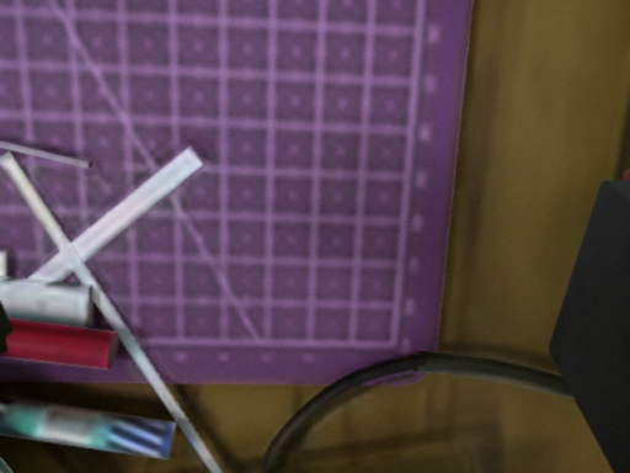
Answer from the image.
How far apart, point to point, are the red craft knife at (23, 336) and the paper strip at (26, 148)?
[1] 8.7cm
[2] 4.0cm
[2]

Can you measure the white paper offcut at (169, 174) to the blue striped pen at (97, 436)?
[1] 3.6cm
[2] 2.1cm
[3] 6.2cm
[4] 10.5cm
[3]

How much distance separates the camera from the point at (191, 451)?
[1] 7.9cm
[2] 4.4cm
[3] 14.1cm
[3]

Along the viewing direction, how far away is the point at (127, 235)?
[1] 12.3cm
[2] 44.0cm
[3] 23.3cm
[1]

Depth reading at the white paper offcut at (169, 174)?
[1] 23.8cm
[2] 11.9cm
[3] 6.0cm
[2]

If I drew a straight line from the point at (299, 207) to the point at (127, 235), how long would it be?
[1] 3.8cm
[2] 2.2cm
[1]

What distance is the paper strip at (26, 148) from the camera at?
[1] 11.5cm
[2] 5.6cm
[1]

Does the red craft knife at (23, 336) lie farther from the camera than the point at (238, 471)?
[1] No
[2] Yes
[1]

